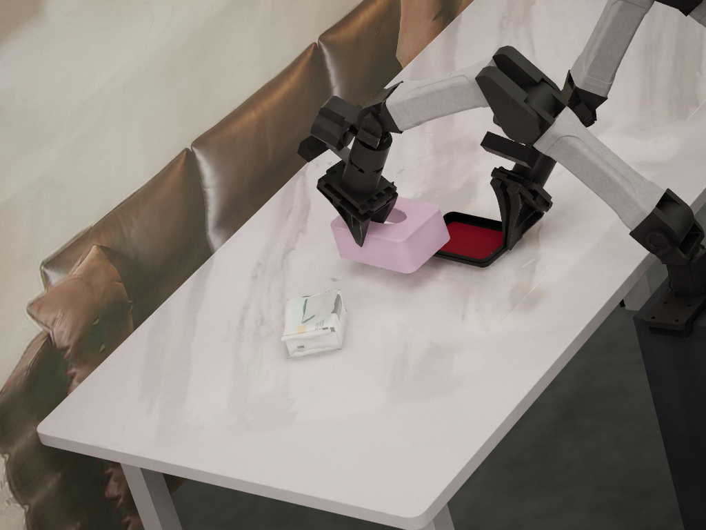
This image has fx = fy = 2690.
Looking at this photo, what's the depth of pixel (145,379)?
The depth is 4.23 m.
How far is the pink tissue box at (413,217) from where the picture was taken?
Estimated at 4.24 m.
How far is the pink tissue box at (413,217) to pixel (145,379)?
I'd say 0.49 m.
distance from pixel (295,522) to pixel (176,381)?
Just about 0.97 m.
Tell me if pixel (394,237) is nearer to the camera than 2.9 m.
no
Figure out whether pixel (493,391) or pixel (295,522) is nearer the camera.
Pixel (493,391) sits closer.
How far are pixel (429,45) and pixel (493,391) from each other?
The distance is about 1.21 m.
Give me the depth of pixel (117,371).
Maybe 4.27 m.
